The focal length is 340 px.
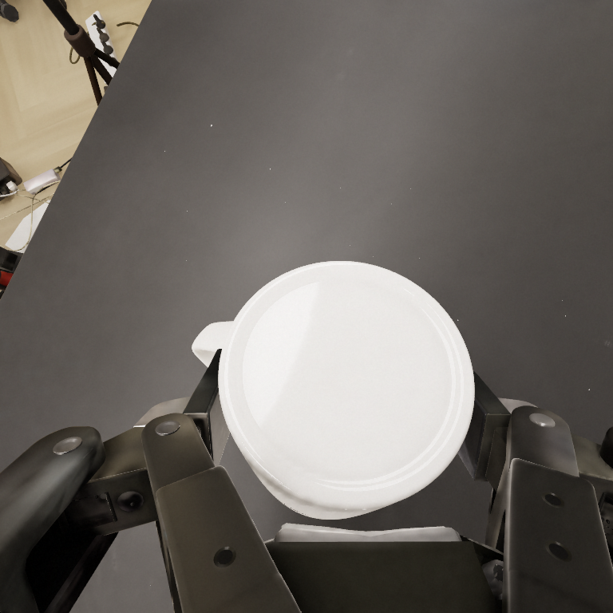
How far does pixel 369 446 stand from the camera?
8.3 centimetres

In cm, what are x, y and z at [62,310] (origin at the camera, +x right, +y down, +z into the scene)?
(-20.8, 0.3, 29.2)

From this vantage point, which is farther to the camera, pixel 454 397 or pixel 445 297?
pixel 445 297

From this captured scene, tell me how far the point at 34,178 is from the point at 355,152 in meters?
1.379

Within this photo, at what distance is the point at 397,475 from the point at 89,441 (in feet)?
0.223

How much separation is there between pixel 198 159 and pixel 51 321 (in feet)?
0.622

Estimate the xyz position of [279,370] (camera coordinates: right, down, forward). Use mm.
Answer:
(-7, 17, 93)

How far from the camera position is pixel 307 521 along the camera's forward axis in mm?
241

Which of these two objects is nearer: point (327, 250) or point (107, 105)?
point (327, 250)

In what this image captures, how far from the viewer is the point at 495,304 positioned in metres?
0.261

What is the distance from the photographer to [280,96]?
1.042ft

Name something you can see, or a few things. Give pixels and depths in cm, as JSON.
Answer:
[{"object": "white mug", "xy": [322, 342], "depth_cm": 9.7}]

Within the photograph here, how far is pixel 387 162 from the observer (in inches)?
11.58

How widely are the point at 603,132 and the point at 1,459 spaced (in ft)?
1.815

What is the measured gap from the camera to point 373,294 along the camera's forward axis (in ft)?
0.342

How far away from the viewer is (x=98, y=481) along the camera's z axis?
70 millimetres

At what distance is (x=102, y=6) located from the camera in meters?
1.374

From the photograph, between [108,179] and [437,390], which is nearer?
[437,390]
